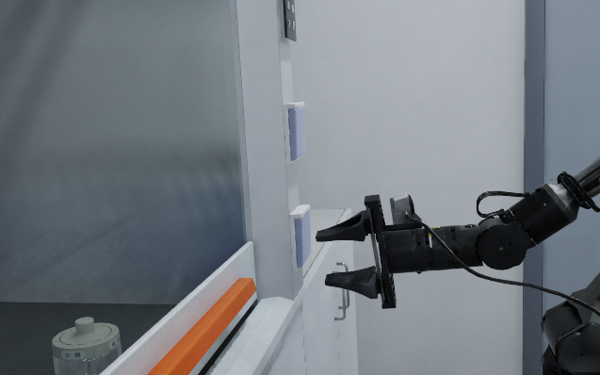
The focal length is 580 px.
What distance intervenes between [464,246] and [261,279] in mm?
411

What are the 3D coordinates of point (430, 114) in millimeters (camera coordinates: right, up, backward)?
(508, 283, -2253)

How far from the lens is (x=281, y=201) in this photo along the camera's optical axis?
3.347ft

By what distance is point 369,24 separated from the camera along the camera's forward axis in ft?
7.36

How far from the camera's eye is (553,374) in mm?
743

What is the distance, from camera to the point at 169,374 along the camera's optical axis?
1.998 feet

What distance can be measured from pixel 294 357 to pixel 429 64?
1.48 meters

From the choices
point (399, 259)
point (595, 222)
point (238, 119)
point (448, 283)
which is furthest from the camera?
point (448, 283)

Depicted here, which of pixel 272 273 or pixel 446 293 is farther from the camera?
pixel 446 293

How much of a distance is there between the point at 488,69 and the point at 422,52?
0.25 m

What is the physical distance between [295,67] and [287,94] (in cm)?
131.9

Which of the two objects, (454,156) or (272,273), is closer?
(272,273)

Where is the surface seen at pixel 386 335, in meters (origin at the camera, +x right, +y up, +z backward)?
(0.362, -0.620, -2.430)

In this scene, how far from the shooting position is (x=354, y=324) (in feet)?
6.70

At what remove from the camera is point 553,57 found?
210.3 cm

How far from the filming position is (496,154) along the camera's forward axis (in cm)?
223.1

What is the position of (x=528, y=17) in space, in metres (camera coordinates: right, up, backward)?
(0.822, 0.611, -2.087)

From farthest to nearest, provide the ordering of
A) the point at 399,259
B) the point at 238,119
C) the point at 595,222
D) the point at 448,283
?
the point at 448,283 > the point at 595,222 > the point at 238,119 > the point at 399,259

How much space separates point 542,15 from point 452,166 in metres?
0.63

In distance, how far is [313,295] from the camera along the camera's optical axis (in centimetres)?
128.0

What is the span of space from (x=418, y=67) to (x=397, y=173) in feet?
1.38

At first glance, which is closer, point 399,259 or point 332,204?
point 399,259

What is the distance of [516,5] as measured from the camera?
2133mm
